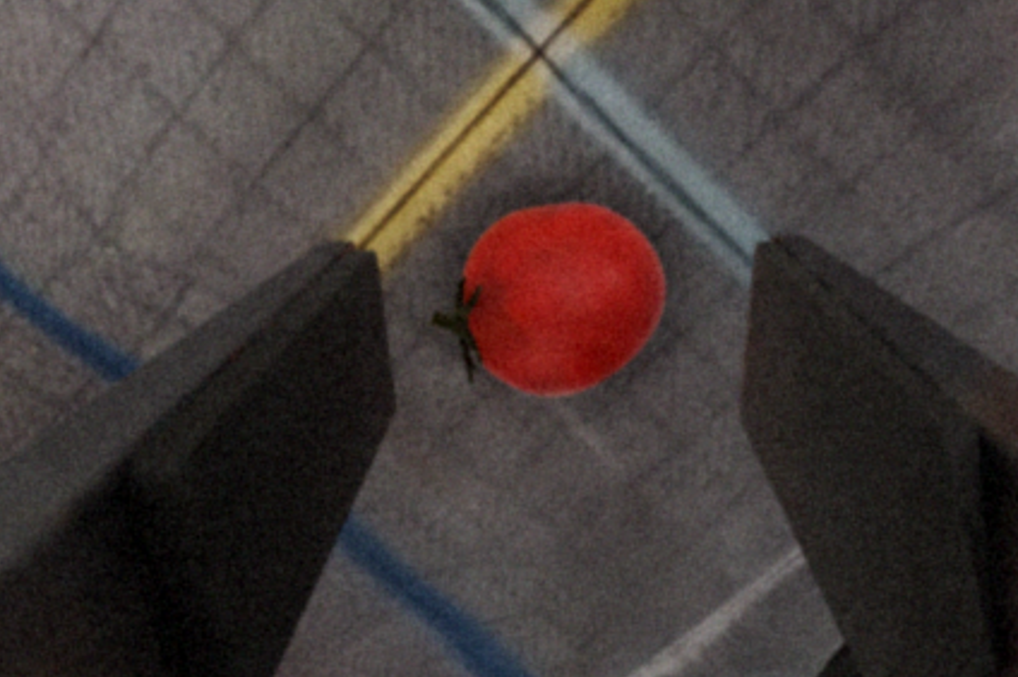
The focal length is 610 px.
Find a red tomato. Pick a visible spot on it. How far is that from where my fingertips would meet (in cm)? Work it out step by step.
Where the fingertips would meet: pixel (563, 331), depth: about 7.7 cm
Red tomato: pixel (587, 274), depth: about 8.4 cm
Forward = object depth - fingertip depth = 8.4 - 7.7 = 0.7 cm
Right of the fingertips: about 0.3 cm
Down from the fingertips: about -0.7 cm
Straight-line distance = sqrt(forward^2 + right^2 + down^2) = sqrt(0.7^2 + 0.3^2 + (-0.7)^2) = 1.0 cm
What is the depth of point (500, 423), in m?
0.125
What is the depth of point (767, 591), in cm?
13.5
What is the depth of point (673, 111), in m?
0.107
